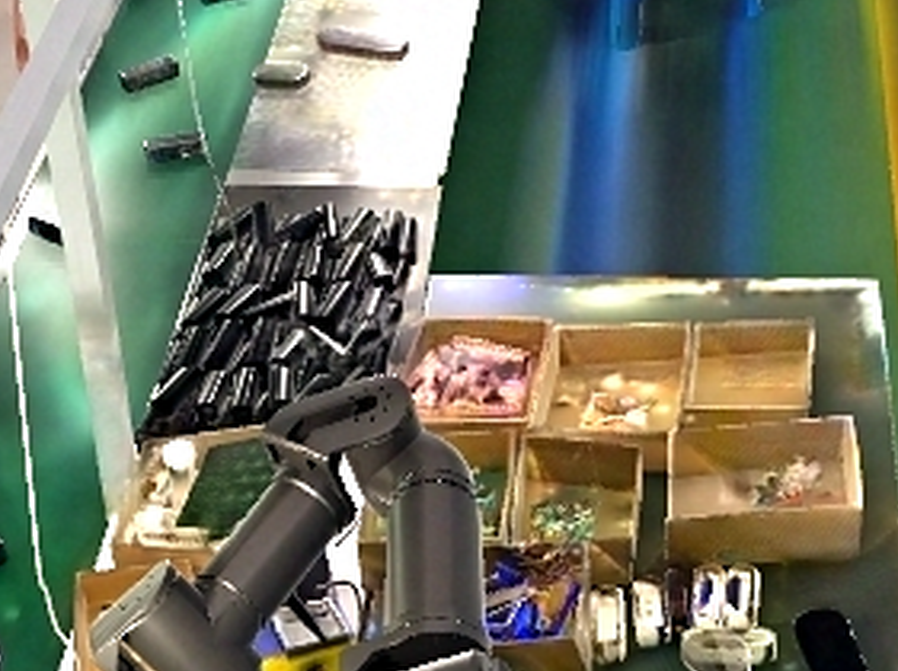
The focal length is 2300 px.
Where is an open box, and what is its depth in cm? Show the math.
Position in the image: (695, 490)
Endpoints: (668, 499), (858, 485)
Apparent size = √((858 - 668)² + (499 - 485)²) = 191 px
True size ≈ 23.0 cm
Depth = focal length × true size / apparent size = 2300 × 23.0 / 191 = 277.0 cm
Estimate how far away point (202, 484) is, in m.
2.789
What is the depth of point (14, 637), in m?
2.695
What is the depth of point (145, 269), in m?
3.311
